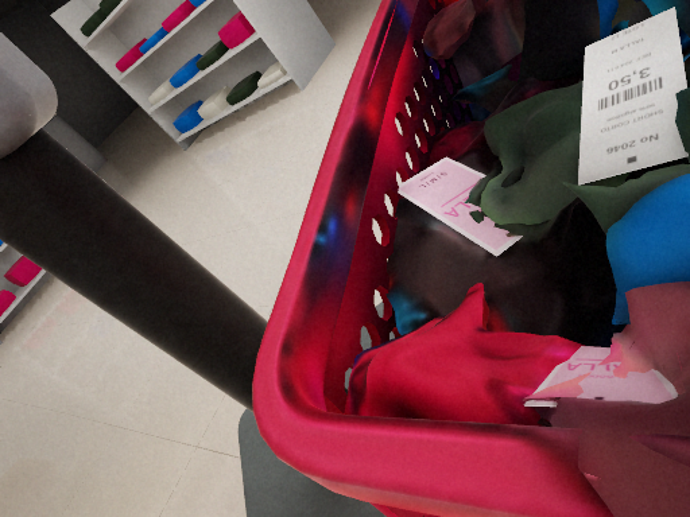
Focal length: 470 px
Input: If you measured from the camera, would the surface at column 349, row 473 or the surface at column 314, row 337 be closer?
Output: the surface at column 349, row 473
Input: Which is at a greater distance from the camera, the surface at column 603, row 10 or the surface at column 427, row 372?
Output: the surface at column 603, row 10
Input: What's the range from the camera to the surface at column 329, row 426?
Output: roughly 0.154 meters
